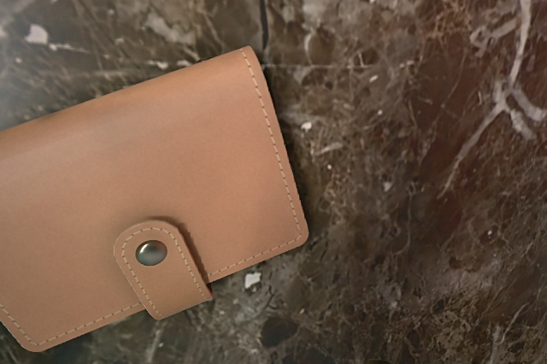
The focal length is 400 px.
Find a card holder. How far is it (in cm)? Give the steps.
Position in the image: (151, 210)
Endpoints: (72, 105), (142, 310)
Apparent size = sqrt((142 - 72)^2 + (310 - 105)^2) = 217 px
Actual size ≈ 7.2 cm
Distance = focal length * actual size / apparent size = 400 * 7.2 / 217 = 13.3 cm
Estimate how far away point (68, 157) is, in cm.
11.3
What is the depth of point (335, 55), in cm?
14.3
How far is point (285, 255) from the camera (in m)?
0.164
